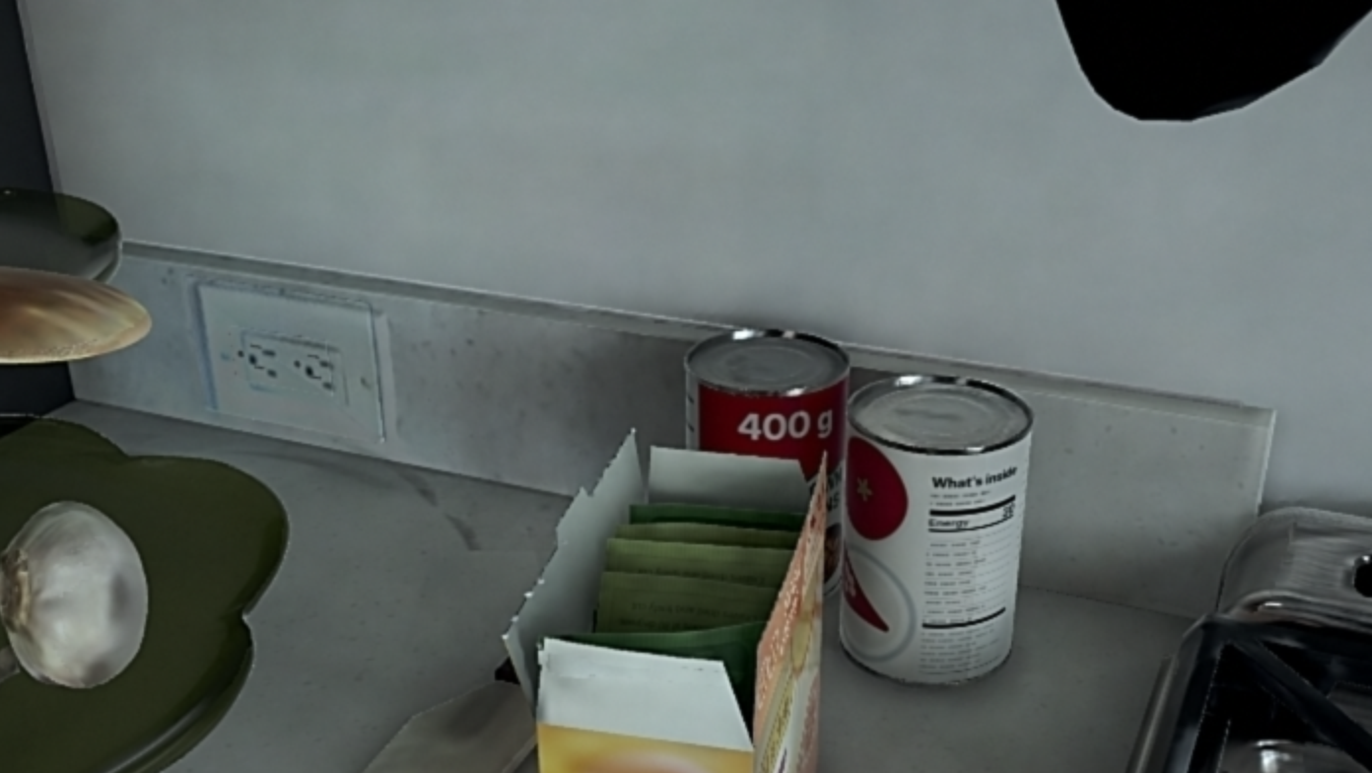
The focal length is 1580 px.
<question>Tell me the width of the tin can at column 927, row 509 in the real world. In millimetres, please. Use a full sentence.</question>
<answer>To grasp the tin can at column 927, row 509, the gripper must open about 73 mm.</answer>
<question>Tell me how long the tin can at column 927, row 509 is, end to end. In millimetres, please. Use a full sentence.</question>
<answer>End to end, the tin can at column 927, row 509 spans about 135 mm.</answer>
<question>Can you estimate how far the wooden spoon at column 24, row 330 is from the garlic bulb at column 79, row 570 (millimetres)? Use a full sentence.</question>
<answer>The Euclidean distance from the garlic bulb at column 79, row 570 to the wooden spoon at column 24, row 330 measures 102 mm.</answer>
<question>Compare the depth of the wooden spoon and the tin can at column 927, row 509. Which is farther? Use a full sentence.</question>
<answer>In terms of distance to the camera, between the wooden spoon and the tin can at column 927, row 509 the larger belongs to the tin can.</answer>
